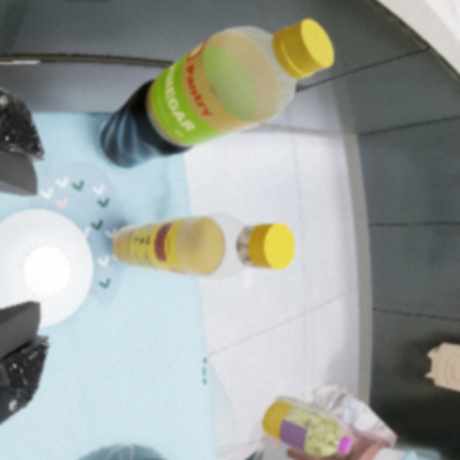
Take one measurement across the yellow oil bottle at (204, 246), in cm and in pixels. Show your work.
Actual span ≈ 4.2 cm
Edge pixels: (204, 214), (204, 277)
Span in pixels = 277 − 214 = 63 px
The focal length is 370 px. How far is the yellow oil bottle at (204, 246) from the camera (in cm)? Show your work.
Distance from the camera = focal length × actual span / span in pixels = 370 × 4.2 / 63 = 24.7 cm
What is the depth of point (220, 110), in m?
0.207
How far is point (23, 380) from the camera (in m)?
0.144
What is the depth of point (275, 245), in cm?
20.3
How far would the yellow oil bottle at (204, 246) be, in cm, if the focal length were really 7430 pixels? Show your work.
Distance from the camera = focal length × actual span / span in pixels = 7430 × 4.2 / 63 = 495.3 cm
